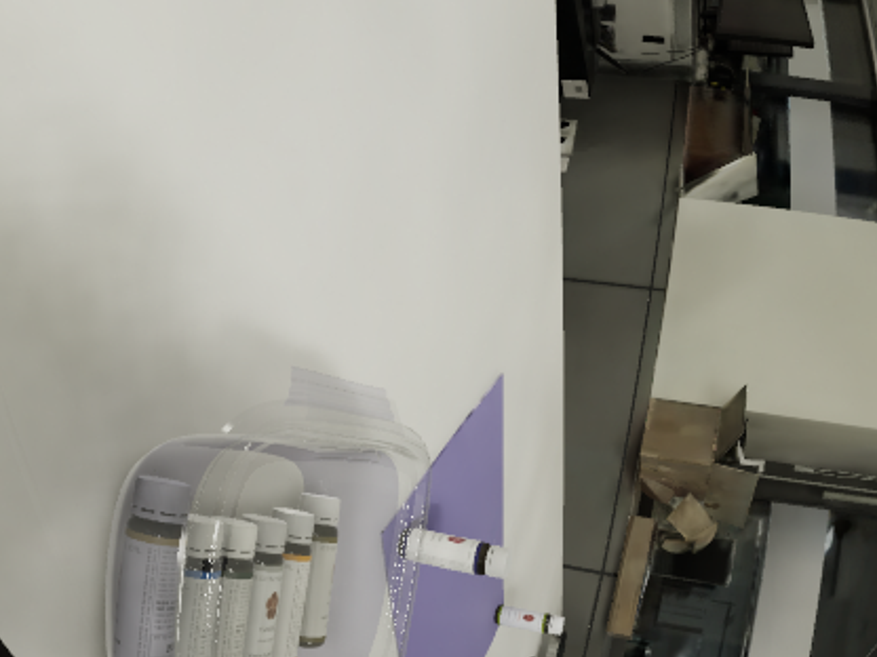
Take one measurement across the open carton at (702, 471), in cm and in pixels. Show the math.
Physical size ≈ 38.9 cm
Edge pixels: (692, 404), (712, 538)
Apparent size = √((712 - 692)² + (538 - 404)²) = 135 px
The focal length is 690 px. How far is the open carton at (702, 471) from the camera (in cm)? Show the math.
Distance from the camera = focal length × physical size / apparent size = 690 × 38.9 / 135 = 198.8 cm
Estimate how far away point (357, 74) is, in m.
0.34
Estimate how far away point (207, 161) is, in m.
0.25
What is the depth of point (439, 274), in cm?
49.5
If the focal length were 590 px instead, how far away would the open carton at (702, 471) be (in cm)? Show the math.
Distance from the camera = focal length × physical size / apparent size = 590 × 38.9 / 135 = 170.0 cm
